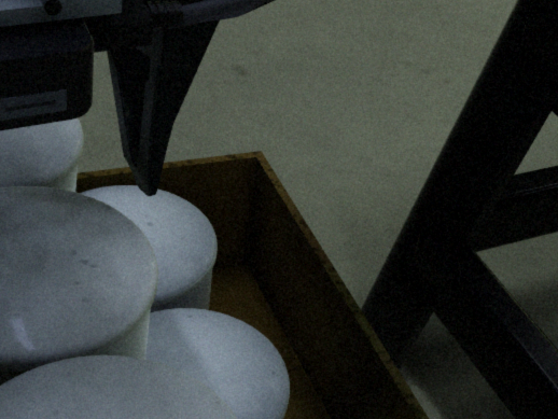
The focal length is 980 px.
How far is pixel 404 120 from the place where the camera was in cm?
78.0

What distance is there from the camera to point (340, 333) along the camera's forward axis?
496 millimetres

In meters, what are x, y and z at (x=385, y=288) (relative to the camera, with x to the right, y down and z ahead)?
(0.062, 0.046, 0.565)

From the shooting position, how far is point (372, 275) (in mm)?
632

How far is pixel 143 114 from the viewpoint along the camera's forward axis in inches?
14.37

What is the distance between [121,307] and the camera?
0.347 meters

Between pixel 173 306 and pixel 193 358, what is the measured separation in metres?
0.056

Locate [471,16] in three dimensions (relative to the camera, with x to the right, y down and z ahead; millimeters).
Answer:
(183, -184, 932)

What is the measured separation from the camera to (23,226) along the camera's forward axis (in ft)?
1.197

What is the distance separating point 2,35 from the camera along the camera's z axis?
25.5cm

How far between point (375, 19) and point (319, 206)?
28.8 centimetres

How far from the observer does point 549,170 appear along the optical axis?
0.576 m

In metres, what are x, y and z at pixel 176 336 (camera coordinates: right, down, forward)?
(-0.047, 0.058, 0.450)

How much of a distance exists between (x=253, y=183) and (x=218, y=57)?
0.888ft

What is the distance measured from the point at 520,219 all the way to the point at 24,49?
37.9 centimetres

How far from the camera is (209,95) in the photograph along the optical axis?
781mm
